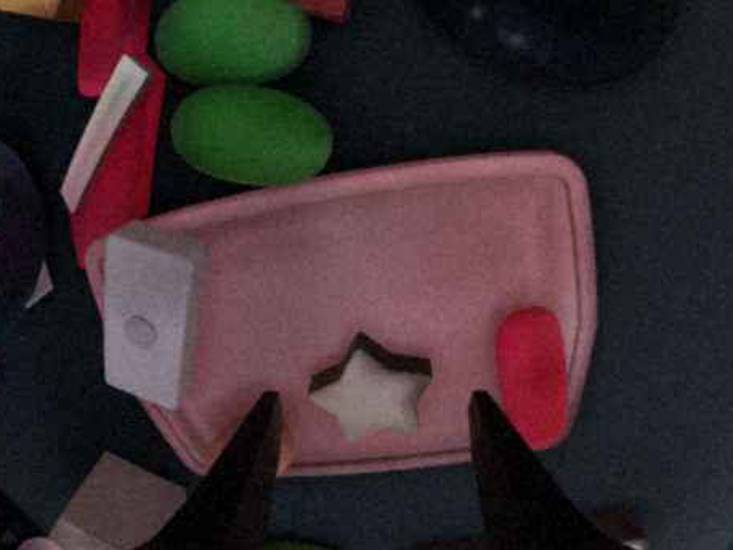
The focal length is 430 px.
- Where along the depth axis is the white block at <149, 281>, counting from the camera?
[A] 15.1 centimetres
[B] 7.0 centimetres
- A
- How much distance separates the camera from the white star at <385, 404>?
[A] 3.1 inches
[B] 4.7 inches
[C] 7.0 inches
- C
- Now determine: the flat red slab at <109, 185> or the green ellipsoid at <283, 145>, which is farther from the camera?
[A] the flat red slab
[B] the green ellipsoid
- A
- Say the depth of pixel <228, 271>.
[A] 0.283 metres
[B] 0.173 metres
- B
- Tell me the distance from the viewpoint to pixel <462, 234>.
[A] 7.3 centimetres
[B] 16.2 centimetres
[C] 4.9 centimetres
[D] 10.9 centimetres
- B
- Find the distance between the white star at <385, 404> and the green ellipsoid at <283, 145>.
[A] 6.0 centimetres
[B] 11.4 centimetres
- B
